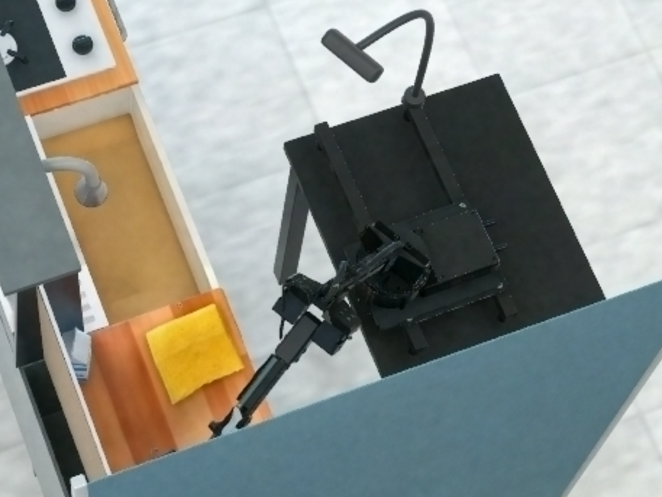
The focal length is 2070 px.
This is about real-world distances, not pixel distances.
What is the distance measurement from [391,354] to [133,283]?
397mm

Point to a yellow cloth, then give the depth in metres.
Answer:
[191, 365], 2.860 metres

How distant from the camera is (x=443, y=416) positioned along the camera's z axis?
235.7cm

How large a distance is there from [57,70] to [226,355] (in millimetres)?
501

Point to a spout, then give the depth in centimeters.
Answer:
(86,190), 279.4 centimeters

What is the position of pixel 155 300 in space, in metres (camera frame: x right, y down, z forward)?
(-0.254, 0.076, 3.019)

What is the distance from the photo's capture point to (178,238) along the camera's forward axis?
3057mm

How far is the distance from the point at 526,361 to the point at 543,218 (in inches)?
30.61

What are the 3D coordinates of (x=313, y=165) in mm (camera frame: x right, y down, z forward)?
(-25, -121, 3030)

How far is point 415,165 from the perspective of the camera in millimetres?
3045

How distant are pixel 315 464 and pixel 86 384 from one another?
60.8cm

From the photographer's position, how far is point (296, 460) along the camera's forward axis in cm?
227.9

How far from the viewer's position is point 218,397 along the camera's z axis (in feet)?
9.362

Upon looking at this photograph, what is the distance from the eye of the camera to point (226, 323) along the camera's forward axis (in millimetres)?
2896

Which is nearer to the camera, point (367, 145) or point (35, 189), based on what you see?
point (35, 189)

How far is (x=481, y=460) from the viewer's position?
103.62 inches

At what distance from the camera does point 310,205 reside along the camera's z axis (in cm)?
300.6

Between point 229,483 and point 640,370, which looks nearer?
point 229,483

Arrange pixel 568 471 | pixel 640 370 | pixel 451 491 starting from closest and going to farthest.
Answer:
pixel 640 370
pixel 451 491
pixel 568 471
